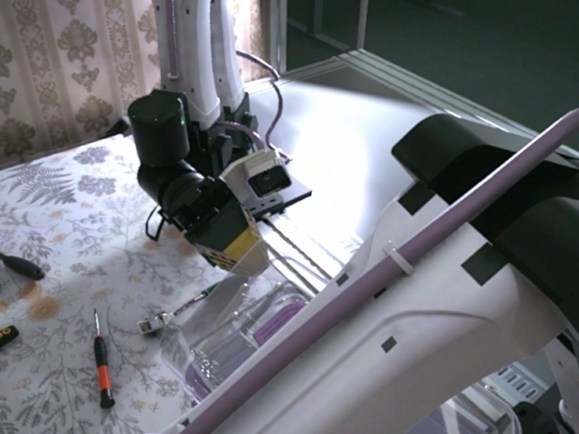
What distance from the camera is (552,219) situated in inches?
6.78

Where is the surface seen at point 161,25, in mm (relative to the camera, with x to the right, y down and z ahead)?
(-136, -203, 614)

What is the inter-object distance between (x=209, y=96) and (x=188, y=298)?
0.810ft

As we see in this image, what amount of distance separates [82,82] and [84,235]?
13.04 inches

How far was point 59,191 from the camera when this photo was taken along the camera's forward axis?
2.911 feet

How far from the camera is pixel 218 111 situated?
69.9 cm

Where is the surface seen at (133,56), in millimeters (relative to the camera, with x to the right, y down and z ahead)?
(-279, -286, 1032)

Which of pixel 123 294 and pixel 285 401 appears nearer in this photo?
pixel 285 401

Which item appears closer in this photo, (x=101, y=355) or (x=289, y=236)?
(x=101, y=355)

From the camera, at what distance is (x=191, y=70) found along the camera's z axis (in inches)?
24.95

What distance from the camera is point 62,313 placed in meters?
0.688

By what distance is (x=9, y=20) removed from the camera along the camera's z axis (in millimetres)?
881

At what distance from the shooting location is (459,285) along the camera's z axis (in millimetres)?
183

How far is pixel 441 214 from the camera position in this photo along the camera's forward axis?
195mm

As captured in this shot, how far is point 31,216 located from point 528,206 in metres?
0.760

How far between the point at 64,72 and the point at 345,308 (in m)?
0.915

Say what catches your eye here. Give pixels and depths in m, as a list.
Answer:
- ratchet wrench [145,325]: 0.645 m
